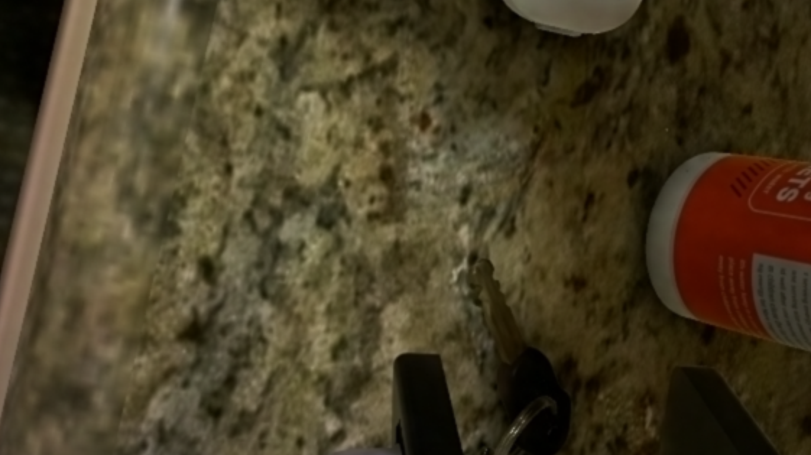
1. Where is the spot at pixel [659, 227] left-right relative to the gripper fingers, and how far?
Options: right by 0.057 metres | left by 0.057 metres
right by 0.057 metres
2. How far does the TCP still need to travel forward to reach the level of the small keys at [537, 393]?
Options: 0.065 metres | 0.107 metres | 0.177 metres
0.107 metres
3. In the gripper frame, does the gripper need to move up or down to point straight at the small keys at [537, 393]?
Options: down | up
down
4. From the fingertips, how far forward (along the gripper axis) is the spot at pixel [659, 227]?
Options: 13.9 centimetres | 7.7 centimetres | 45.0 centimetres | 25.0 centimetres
13.9 centimetres
